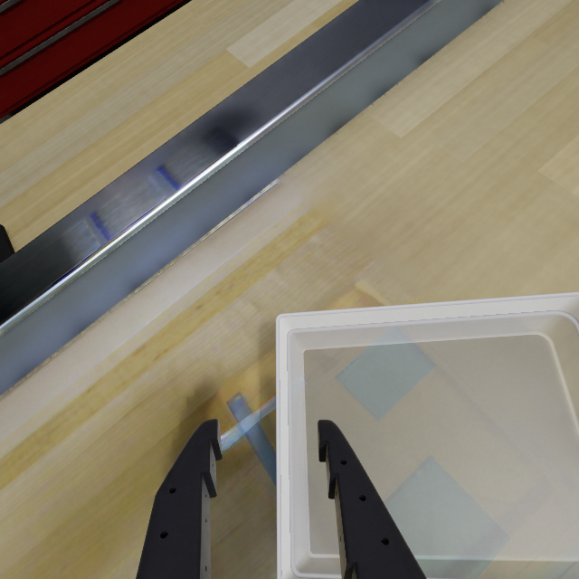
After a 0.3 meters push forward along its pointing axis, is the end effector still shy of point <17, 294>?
nope

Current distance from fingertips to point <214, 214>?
The separation between the fingertips and point <214, 214> measures 0.196 meters.

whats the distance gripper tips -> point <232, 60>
The gap from the gripper tips to point <232, 60> is around 0.376 meters.

